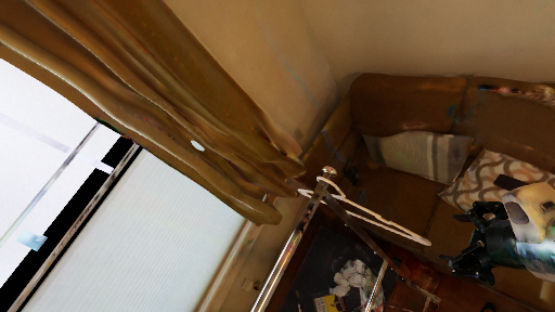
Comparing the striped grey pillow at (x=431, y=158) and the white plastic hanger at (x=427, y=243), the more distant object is the striped grey pillow.
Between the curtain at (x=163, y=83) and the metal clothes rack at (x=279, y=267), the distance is 2.7 feet.
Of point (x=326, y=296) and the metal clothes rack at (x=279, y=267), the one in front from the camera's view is the metal clothes rack at (x=279, y=267).
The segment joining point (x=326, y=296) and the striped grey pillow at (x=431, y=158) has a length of 3.4 feet.
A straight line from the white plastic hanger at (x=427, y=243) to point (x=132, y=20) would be 3.8 feet long.
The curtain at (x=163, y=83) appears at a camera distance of 3.2 feet.
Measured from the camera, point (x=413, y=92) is 4.9 feet away.
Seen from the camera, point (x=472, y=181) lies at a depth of 4.3 feet.
